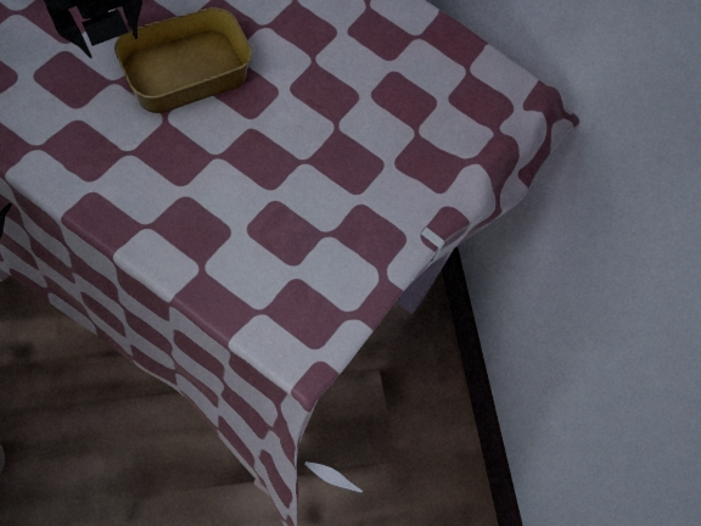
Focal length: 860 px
additional distance pixel [375, 487] beyond pixel [12, 32]	0.6 metres
est. distance the yellow-brown rectangular container at [220, 46] to pixel [375, 487]	1.0 metres
the yellow-brown rectangular container at [220, 46] depth from viewpoint	1.2 metres
more remote of pixel [132, 436] and pixel [183, 0]	pixel [132, 436]
distance from camera to pixel [216, 364]	1.1 metres
